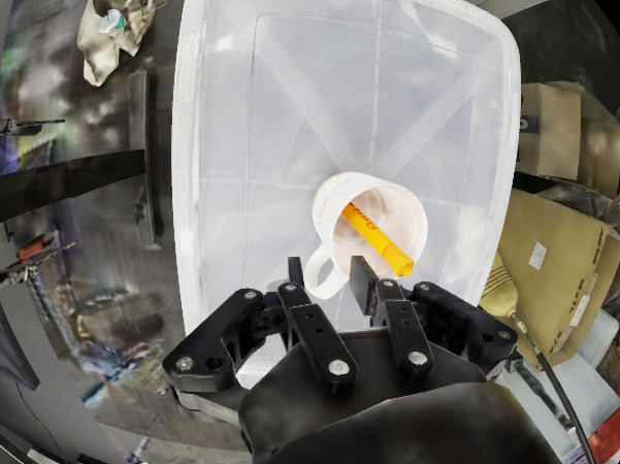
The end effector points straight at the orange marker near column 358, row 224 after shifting forty-six millimetres to the right and seven millimetres up.
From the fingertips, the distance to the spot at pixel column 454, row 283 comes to two hundred ninety-three millimetres.
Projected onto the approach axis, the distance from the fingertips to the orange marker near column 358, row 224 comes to eighty-four millimetres.
